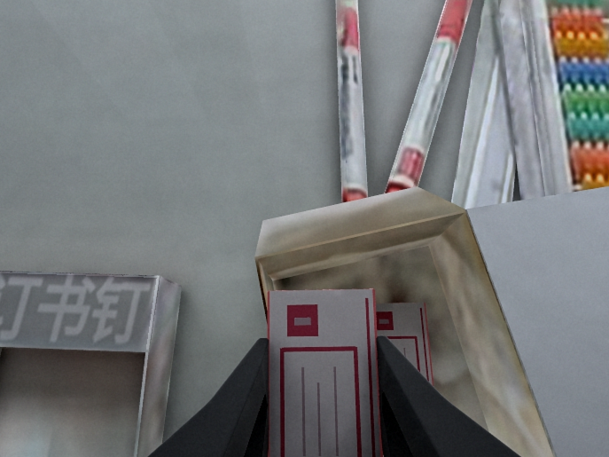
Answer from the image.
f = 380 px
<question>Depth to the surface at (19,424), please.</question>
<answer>Approximately 18.4 centimetres.</answer>
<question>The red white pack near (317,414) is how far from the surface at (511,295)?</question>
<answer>Just about 8.8 centimetres.</answer>
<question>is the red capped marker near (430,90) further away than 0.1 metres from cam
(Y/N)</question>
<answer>Y</answer>
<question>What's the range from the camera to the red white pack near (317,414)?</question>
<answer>It's 10.1 centimetres away.</answer>
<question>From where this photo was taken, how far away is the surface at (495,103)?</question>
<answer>22.5 centimetres from the camera.</answer>
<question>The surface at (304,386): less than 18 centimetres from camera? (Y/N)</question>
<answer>Y</answer>
